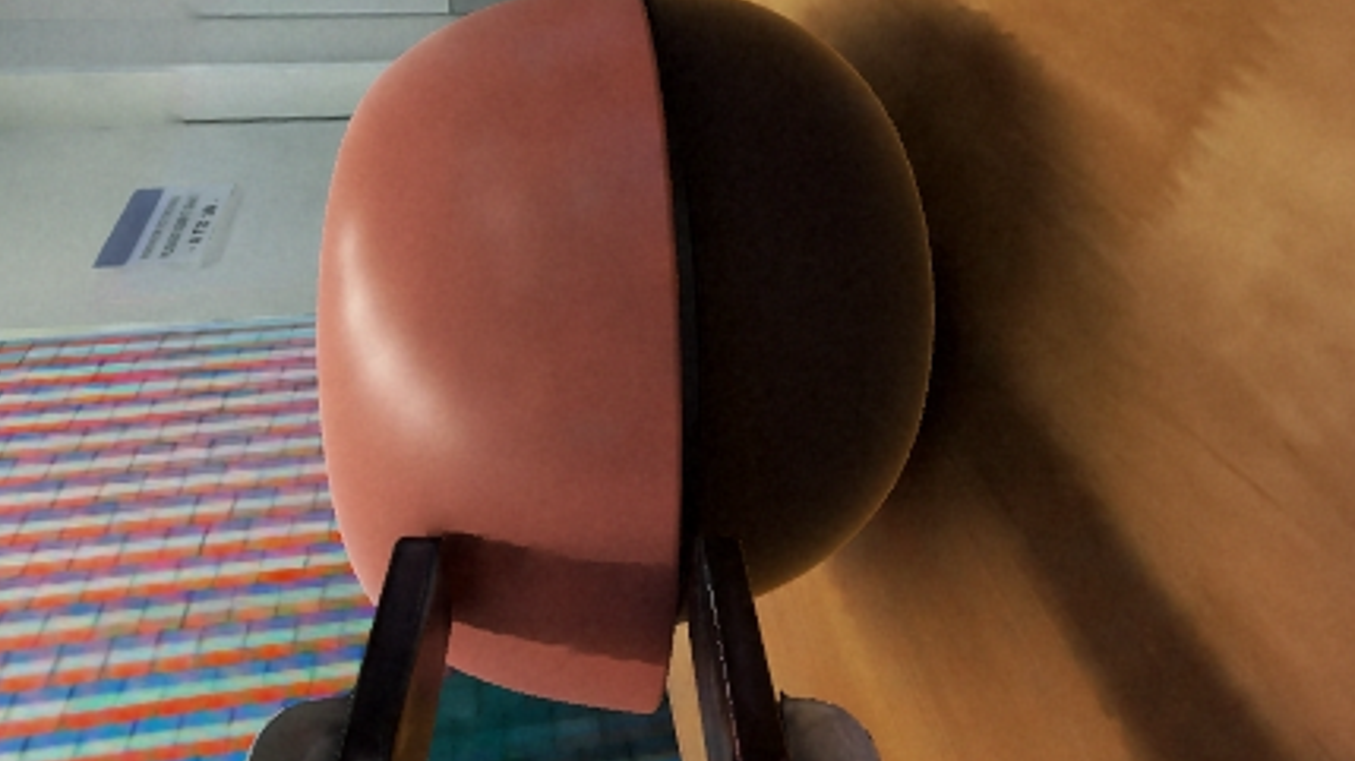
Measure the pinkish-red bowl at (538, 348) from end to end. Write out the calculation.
True size ≈ 12.7 cm
Edges: (499, 3), (499, 685)
Size in the image = 685 − 3 = 682 px
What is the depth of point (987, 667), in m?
0.17
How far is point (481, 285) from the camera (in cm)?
12.2
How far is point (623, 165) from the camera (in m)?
0.12
